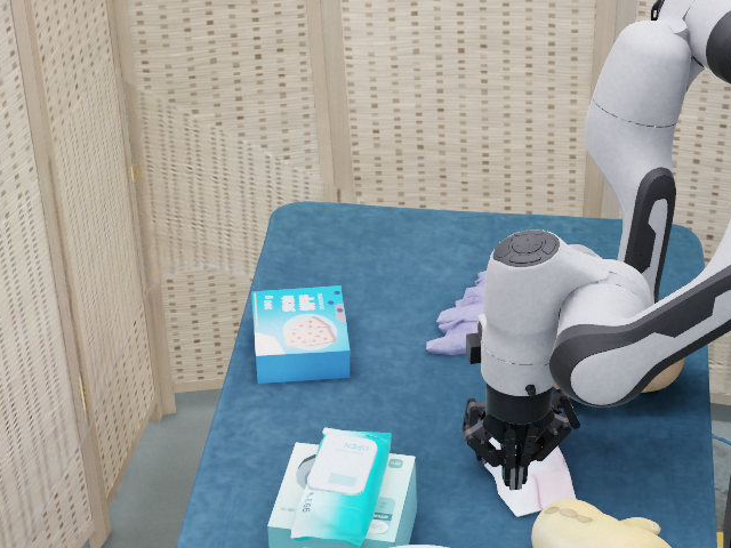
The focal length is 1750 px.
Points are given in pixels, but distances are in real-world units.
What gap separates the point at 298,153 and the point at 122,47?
401 millimetres

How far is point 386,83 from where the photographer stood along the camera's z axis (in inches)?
127.50

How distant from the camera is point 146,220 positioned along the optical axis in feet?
11.04

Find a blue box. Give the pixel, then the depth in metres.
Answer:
(296, 348), 2.561 metres

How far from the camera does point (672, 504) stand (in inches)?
92.87

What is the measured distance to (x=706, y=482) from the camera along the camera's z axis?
7.851ft

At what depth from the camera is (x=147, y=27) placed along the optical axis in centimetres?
312.8

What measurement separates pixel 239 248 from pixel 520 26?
714 millimetres

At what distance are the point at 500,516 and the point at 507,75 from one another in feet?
3.66

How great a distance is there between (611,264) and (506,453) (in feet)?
0.90

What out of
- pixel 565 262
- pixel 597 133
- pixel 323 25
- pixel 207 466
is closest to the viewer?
pixel 565 262

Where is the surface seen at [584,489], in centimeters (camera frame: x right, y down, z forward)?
(29.8, 29.3, 238.5)

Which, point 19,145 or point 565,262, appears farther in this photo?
point 19,145

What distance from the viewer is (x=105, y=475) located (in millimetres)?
3315

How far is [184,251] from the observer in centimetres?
342.0

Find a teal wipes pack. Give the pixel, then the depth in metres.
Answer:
[343,512], 2.172 metres

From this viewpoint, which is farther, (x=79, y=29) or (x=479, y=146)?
(x=479, y=146)

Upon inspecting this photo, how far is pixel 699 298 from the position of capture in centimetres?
175.1

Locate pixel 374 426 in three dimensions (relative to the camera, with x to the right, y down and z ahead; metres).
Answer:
(0.012, 0.218, 2.497)
